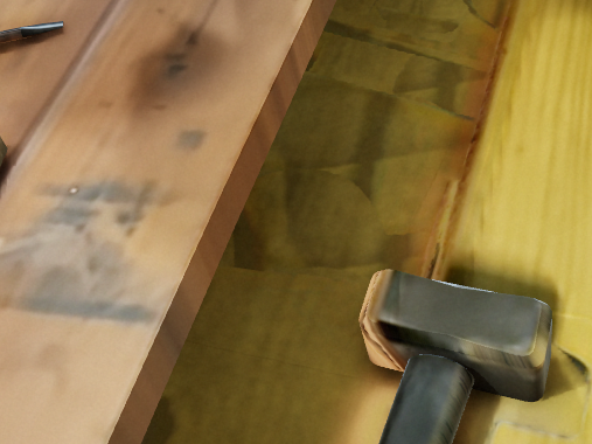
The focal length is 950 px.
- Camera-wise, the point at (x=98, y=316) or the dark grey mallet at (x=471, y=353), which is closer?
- the point at (x=98, y=316)
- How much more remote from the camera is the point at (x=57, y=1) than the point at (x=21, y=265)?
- 5.1 in
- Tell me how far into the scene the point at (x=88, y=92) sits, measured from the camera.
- 18.6 in
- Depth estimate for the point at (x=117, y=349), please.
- 14.2 in
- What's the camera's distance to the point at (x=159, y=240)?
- 15.6 in
